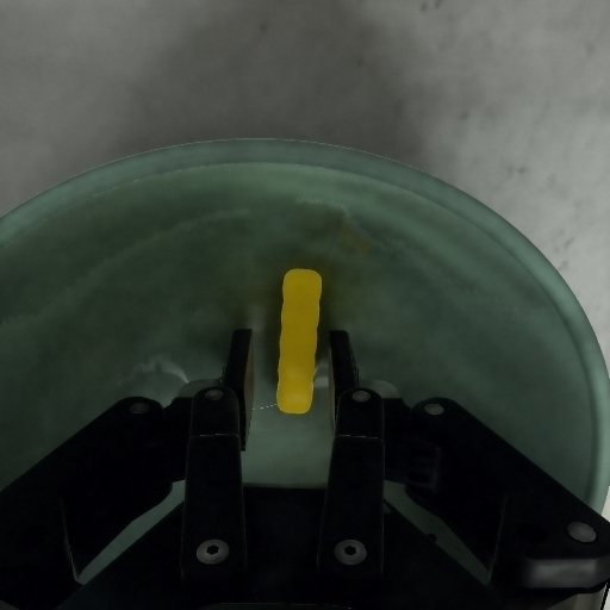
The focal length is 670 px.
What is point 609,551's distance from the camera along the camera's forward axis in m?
0.127

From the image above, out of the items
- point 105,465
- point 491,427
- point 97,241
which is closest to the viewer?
point 105,465

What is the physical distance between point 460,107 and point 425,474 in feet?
0.369

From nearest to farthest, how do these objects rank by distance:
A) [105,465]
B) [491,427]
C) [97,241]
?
[105,465] < [97,241] < [491,427]

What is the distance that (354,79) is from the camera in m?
0.201

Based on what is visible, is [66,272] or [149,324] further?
[149,324]

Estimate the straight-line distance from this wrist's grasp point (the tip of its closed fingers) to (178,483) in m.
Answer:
0.059

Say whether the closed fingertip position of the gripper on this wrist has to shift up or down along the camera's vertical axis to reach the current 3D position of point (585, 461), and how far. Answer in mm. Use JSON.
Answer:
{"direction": "down", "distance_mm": 20}

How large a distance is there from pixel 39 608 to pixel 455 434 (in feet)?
0.315

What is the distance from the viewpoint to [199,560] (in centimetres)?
11.9

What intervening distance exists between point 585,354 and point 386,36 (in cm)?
11.1

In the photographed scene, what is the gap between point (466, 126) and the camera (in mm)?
210

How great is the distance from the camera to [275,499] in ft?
0.468

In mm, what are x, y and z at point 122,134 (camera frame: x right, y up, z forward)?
(-55, 51, 200)

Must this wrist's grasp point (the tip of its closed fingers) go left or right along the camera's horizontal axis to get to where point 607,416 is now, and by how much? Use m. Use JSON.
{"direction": "right", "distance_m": 0.072}

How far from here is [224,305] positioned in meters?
0.217

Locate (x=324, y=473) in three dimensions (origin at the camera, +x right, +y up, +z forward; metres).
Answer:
(0.007, -0.059, 0.234)

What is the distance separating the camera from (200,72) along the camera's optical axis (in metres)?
0.195

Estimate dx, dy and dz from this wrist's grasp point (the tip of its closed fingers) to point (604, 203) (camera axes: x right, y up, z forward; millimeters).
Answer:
(105, 52, 5)

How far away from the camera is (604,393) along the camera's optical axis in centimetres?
14.7

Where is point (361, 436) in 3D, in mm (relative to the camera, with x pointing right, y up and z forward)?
(13, -30, 154)

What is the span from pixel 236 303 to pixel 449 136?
0.086 m

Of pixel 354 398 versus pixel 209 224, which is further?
pixel 209 224

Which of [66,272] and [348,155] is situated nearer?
[348,155]

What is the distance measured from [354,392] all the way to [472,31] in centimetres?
11.3

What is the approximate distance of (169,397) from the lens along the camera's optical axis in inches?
8.93

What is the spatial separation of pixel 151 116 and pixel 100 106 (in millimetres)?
15
